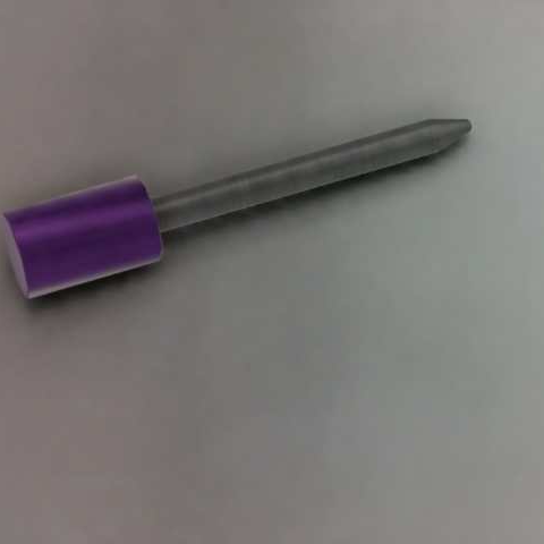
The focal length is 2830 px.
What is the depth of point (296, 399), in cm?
48.1
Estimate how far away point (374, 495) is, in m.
0.476
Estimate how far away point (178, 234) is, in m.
0.489
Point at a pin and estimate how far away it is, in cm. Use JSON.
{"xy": [78, 248], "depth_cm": 47.1}
